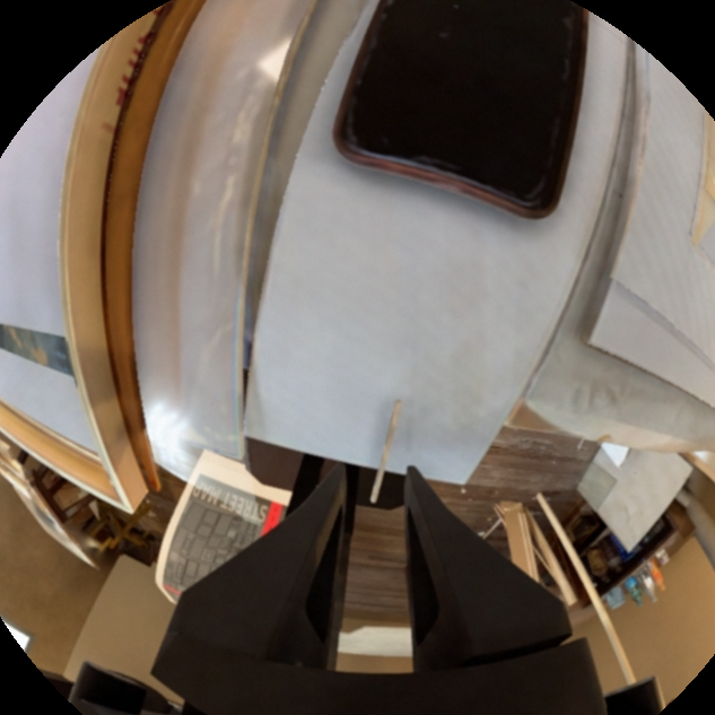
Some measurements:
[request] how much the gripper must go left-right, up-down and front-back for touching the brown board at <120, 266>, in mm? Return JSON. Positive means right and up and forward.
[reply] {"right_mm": -101, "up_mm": 84, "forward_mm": 12}
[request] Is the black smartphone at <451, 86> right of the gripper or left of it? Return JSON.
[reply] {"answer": "right"}
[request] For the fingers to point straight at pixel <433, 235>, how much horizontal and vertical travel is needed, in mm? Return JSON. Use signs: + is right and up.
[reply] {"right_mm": 18, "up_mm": 83}
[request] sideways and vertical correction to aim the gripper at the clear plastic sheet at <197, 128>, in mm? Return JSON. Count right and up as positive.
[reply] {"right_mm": -62, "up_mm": 129}
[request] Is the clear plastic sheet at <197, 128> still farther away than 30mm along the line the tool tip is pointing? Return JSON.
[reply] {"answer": false}
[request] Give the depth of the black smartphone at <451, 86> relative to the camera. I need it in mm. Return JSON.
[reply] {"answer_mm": 54}
